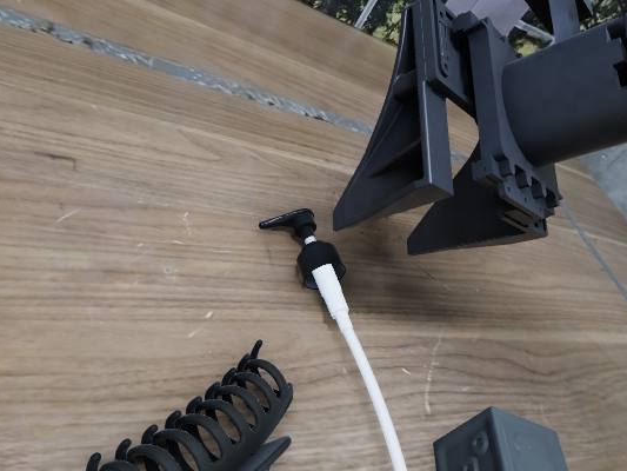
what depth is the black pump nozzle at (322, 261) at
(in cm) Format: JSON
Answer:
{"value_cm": 35.2}
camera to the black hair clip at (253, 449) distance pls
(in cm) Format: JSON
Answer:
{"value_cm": 24.5}
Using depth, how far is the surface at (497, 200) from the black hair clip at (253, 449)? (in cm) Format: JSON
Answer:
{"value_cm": 17.3}
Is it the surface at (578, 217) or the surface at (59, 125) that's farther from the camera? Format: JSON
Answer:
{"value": "surface at (578, 217)"}
